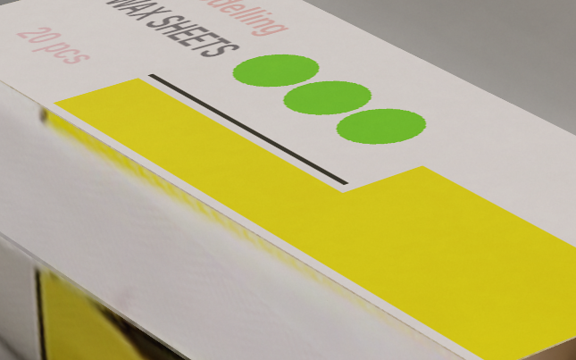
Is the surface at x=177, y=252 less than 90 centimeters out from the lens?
yes
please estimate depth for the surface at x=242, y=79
49.5 centimeters
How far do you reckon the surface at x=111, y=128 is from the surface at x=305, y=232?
5.0 centimeters
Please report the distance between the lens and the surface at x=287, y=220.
44.4 centimeters
